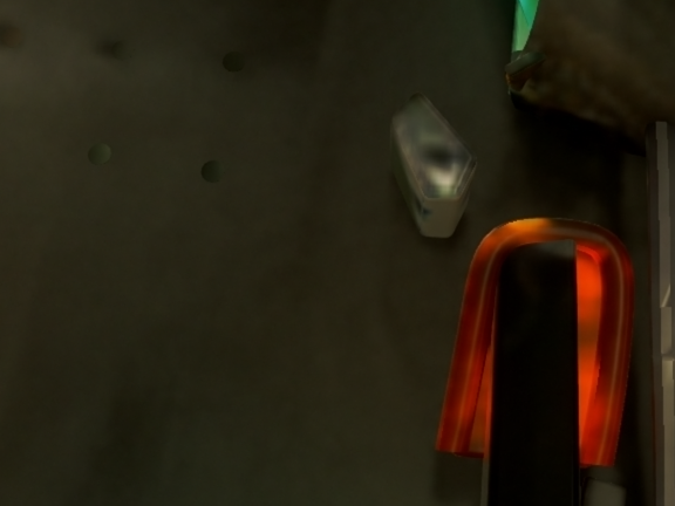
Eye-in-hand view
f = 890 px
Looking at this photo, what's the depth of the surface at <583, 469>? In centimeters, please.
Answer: 16.8 centimeters.
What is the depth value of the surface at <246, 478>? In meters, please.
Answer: 0.170 meters.
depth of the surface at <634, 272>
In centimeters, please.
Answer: 18.0 centimeters.
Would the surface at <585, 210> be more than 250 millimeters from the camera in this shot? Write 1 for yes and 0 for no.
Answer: 0
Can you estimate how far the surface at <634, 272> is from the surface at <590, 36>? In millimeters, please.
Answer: 58 millimeters.
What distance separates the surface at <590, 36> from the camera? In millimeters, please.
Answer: 140 millimeters.
